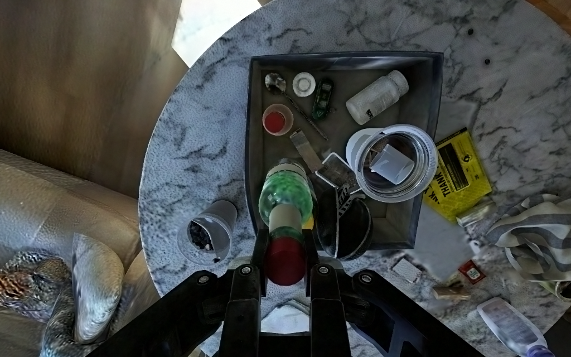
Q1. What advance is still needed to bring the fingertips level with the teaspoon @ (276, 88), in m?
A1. 0.335 metres

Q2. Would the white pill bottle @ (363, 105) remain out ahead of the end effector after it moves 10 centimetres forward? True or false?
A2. true

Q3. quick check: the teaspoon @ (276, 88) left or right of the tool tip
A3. left

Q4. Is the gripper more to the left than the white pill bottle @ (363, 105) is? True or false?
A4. true

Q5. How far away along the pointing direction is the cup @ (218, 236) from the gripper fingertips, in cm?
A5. 21.4 centimetres

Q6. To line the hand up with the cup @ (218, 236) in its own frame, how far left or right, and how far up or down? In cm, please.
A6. left: 11.3 centimetres; down: 12.8 centimetres

